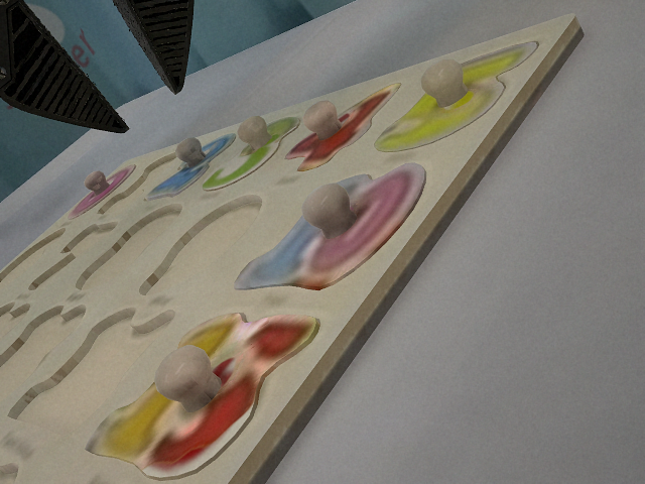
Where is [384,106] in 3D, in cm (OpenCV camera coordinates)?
(1.9, -4.2, 22.5)

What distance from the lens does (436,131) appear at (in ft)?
0.603

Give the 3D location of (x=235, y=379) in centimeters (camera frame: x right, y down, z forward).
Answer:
(-1.7, 2.7, 14.2)

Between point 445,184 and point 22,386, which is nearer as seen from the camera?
point 445,184

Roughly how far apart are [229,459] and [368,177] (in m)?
0.086

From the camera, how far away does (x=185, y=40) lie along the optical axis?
10.78 inches

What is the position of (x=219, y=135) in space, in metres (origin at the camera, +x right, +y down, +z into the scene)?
(-0.047, -0.048, 0.328)

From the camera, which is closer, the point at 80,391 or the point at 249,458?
the point at 249,458

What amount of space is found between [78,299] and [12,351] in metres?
0.030

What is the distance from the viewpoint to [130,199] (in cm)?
34.5

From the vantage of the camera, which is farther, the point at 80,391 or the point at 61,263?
the point at 61,263

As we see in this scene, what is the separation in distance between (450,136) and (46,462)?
12.0 cm

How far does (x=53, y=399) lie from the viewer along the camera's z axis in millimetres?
198

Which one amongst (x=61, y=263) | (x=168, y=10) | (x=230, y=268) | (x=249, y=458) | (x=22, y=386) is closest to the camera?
(x=249, y=458)

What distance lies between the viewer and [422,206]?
156 millimetres

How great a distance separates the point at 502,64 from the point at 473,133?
0.116 feet

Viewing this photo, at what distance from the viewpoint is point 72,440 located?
164mm

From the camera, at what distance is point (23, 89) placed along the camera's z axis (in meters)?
0.251

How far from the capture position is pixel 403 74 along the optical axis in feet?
0.787

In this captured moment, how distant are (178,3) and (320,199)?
13.5 cm

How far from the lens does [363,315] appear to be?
0.138 m

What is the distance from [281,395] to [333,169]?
91mm

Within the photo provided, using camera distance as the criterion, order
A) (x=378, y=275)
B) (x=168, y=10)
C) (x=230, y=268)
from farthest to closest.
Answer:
(x=168, y=10), (x=230, y=268), (x=378, y=275)
